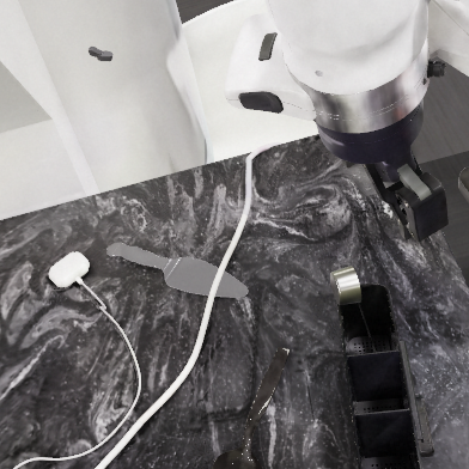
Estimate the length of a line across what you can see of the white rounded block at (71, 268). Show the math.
Actual span ≈ 6.0 cm
Edge pixels: (56, 284), (84, 256)
Span in the image = sqrt((84 - 56)^2 + (284 - 256)^2) = 40 px
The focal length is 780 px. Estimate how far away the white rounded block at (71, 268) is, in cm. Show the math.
Distance from the camera = focal length * actual span / span in the image = 780 * 6.0 / 40 = 117.0 cm
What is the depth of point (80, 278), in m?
1.170
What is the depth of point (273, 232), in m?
1.138
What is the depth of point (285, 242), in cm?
112.1
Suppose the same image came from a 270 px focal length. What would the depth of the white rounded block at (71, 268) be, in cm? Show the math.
Distance from the camera = focal length * actual span / span in the image = 270 * 6.0 / 40 = 40.5 cm
